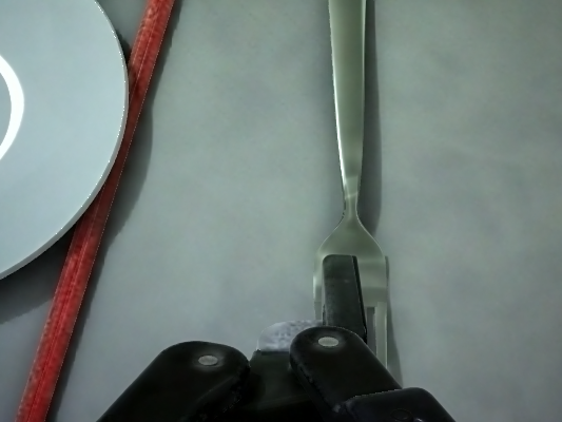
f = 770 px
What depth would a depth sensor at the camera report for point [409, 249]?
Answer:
25.5 centimeters.
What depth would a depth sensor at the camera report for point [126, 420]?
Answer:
10.0 centimeters.
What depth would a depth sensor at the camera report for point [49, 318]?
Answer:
24.3 centimeters.
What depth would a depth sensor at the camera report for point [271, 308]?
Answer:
24.8 centimeters.
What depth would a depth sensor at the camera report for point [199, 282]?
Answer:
25.2 centimeters.
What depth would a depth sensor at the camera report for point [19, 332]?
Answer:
24.7 centimeters.
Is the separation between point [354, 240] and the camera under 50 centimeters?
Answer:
Yep.
